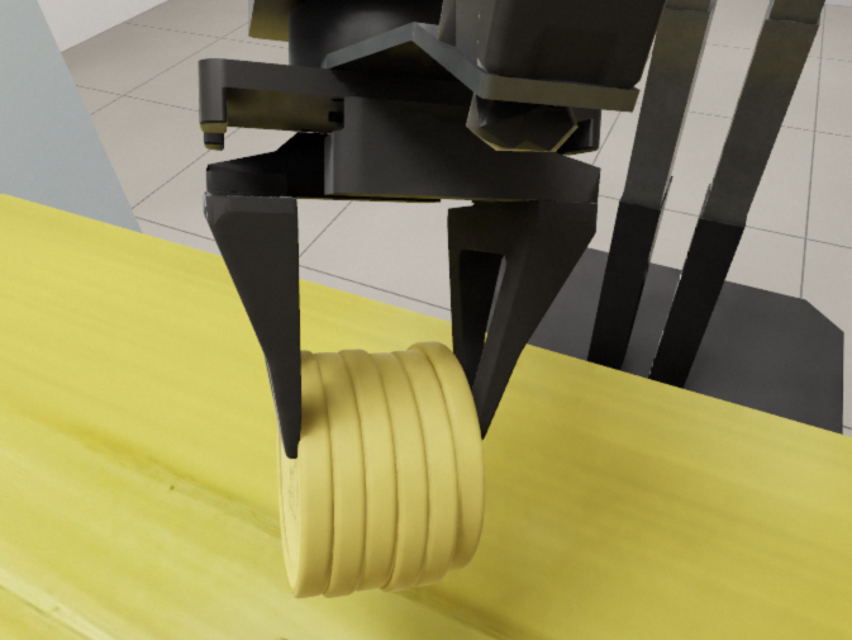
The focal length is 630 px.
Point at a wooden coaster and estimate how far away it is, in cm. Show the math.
Position in the image: (348, 461)
Edge pixels: (337, 353), (345, 595)
Size in the image = sqrt((345 - 337)^2 + (595 - 353)^2) = 242 px
Actual size: about 7.3 cm
Depth = focal length * actual size / size in the image = 630 * 7.3 / 242 = 19.0 cm
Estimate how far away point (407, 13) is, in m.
0.149
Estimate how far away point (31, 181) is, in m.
0.669
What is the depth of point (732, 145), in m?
0.669
